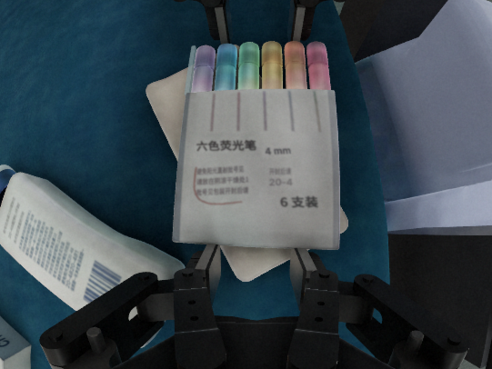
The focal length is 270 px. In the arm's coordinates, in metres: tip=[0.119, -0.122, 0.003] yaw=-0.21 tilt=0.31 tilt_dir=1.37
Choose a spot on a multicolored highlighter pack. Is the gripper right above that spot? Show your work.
Multicolored highlighter pack: at (229, 137)
Spot straight below the gripper: (255, 259)
Gap right in the image ≈ -0.015 m
Gap up in the image ≈ 0.071 m
Image right, in the arm's axes = (cos(yaw), sin(yaw)) = (cos(-0.21), sin(-0.21)) = (0.978, -0.208)
Image up, in the arm's axes = (-sin(yaw), cos(yaw)) = (0.208, 0.978)
Move = gap right * image right + gap up * image up = -0.015 * (0.978, -0.208) + 0.071 * (0.208, 0.978) = (0.000, 0.073) m
Target = tip + move = (0.119, -0.122) + (0.000, 0.073) = (0.119, -0.049) m
Length of the move = sqrt(0.000^2 + 0.073^2) = 0.073 m
Lined up (within 0.02 m)? 0.073 >= 0.02, so no
